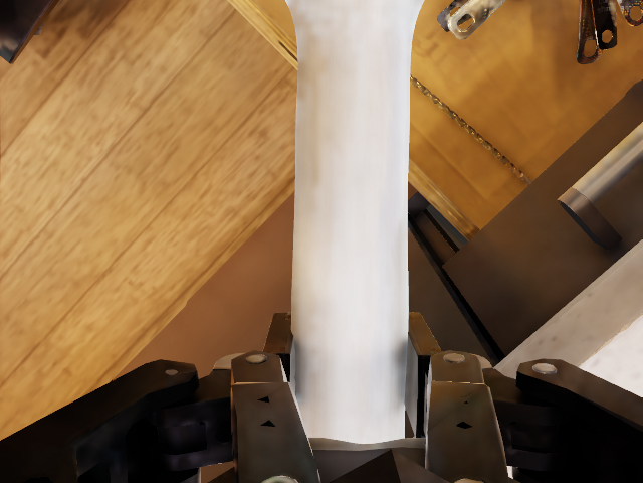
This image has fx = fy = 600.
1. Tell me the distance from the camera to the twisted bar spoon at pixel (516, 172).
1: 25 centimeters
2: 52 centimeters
2
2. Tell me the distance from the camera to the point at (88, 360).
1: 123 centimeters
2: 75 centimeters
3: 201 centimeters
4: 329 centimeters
1
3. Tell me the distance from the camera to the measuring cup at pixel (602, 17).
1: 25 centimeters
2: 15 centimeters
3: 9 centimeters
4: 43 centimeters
4
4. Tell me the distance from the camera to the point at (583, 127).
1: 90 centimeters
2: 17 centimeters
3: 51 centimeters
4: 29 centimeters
3
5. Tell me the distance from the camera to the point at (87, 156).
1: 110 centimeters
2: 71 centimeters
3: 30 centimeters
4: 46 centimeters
1
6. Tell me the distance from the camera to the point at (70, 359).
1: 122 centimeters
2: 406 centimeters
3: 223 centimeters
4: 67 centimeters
1
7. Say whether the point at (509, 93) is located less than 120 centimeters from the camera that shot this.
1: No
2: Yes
2
